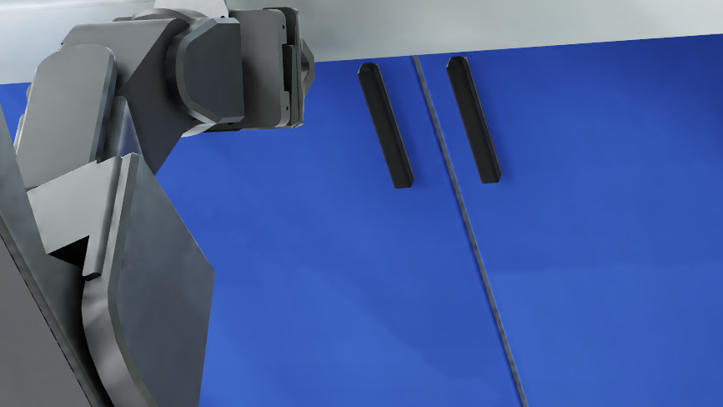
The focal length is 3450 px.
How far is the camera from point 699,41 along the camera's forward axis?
88.27 inches

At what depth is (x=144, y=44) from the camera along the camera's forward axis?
1804mm

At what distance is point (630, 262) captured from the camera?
7.787ft

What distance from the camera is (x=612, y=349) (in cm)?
242.7

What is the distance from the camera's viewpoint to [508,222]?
93.74 inches

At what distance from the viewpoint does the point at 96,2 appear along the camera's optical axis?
208.8 cm

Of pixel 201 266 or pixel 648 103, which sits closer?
pixel 201 266

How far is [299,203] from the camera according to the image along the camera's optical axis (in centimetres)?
242.2

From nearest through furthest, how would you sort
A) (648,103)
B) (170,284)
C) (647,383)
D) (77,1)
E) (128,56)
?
1. (170,284)
2. (128,56)
3. (77,1)
4. (648,103)
5. (647,383)

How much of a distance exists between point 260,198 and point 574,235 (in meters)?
0.23

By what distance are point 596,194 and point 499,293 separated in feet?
0.40

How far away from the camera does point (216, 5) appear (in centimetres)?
190.7

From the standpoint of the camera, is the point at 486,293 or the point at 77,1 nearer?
the point at 77,1

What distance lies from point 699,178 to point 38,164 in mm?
733

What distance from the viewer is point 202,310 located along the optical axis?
163.7 centimetres

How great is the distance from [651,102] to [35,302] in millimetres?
851

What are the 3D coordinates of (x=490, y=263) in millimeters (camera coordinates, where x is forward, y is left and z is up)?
(2409, -90, -42)

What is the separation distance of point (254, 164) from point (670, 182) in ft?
0.97

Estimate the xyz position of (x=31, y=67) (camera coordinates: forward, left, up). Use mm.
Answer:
(2134, 205, 84)

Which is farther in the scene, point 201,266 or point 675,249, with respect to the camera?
point 675,249

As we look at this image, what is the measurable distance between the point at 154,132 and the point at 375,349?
2.340ft

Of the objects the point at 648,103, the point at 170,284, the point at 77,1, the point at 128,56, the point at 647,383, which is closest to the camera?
the point at 170,284

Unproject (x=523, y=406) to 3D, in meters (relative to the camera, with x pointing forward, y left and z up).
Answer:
(2.489, -0.117, -0.147)
